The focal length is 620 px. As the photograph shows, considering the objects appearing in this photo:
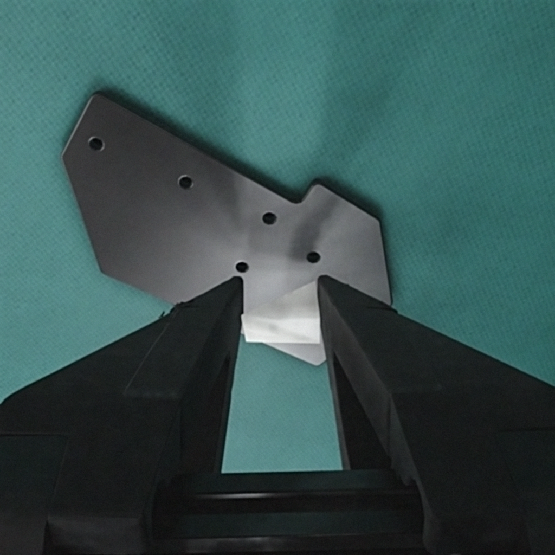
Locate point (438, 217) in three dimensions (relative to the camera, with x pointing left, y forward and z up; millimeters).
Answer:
(-45, 172, 17)

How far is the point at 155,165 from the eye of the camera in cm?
15.9

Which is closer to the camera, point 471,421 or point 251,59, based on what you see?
point 471,421

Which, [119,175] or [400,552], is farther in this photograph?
[119,175]

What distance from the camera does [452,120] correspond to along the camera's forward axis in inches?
6.17

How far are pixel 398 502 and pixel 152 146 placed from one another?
10.7 centimetres

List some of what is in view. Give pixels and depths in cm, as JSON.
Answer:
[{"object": "white trapezoid", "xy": [271, 326], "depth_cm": 15.9}]

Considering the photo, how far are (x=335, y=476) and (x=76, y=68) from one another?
115 mm

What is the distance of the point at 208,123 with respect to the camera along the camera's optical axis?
0.157 metres

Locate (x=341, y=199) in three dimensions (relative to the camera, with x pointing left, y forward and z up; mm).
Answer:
(-17, 165, 21)

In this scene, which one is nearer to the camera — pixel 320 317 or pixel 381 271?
pixel 320 317

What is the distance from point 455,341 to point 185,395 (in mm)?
48

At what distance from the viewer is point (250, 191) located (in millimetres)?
163

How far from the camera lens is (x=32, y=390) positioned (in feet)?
0.287

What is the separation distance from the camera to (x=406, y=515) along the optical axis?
3.11 inches

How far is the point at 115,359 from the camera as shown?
0.100 meters

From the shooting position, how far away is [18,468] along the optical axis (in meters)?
0.075

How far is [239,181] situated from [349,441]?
74 mm
